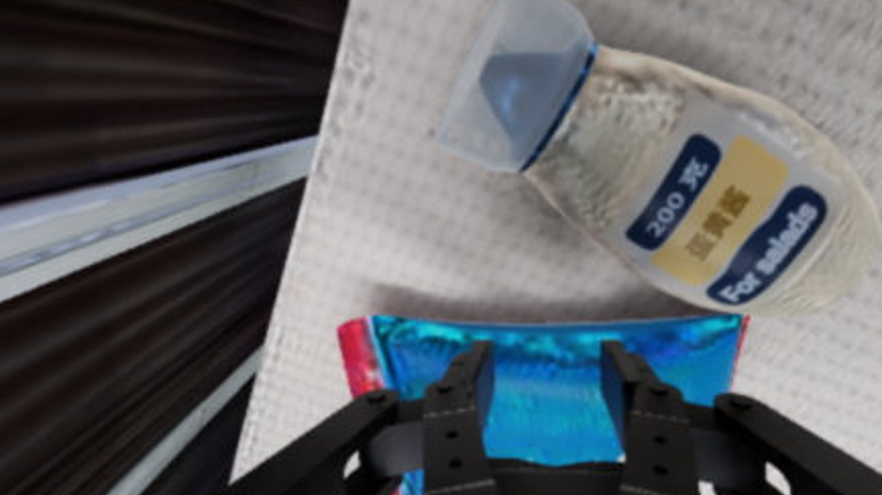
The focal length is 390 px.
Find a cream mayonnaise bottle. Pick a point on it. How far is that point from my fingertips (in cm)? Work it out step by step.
Where the fingertips would meet: pixel (547, 369), depth ≈ 14.8 cm
Cream mayonnaise bottle: pixel (703, 184), depth ≈ 11.7 cm
Forward = object depth − fingertip depth = 11.7 − 14.8 = -3.1 cm
Right of the fingertips ≈ 4.4 cm
Down from the fingertips ≈ -6.7 cm
Total distance = √(forward² + right² + down²) = √((-3.1)² + 4.4² + (-6.7)²) = 8.6 cm
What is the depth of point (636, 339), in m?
0.163
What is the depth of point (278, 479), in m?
0.076
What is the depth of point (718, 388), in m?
0.162
